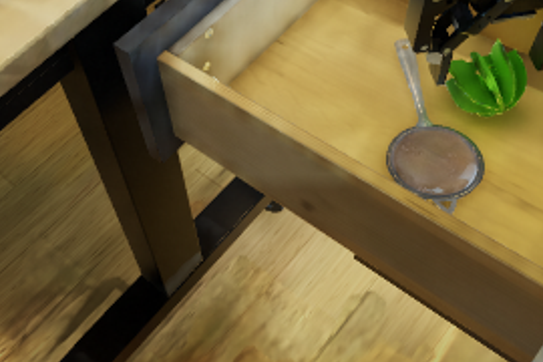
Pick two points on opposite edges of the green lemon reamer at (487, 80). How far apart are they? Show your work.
Physical size ≈ 5.4 cm
Endpoints: (474, 52), (502, 112)
Apparent size = √((502 − 474)² + (112 − 52)²) = 66 px
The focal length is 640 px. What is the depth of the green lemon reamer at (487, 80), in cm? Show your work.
Depth = focal length × physical size ÷ apparent size = 640 × 5.4 ÷ 66 = 52.4 cm
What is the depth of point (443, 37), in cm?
48.5
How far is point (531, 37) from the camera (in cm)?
56.6
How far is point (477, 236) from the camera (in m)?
0.396
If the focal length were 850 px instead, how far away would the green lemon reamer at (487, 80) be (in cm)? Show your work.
Depth = focal length × physical size ÷ apparent size = 850 × 5.4 ÷ 66 = 69.5 cm
